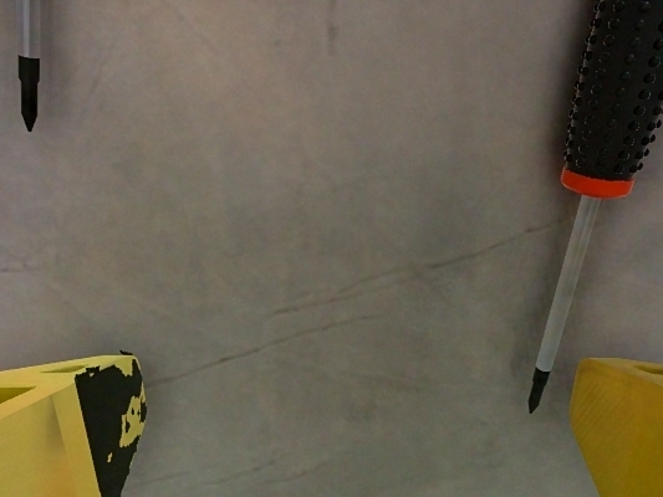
Q: what depth is the surface at column 162, row 459 at
I need it in cm. Just the number.
A: 12.2
Q: what depth is the screwdriver near column 636, row 68 at
I need it in cm. Just the number.
A: 7.2
Q: what depth is the surface at column 485, row 353 at
I need it in cm. Just the number.
A: 10.8
Q: what depth is the surface at column 394, row 423 at
I need it in cm. Just the number.
A: 11.6
Q: what depth is the surface at column 203, row 303 at
I need it in cm. Just the number.
A: 10.4
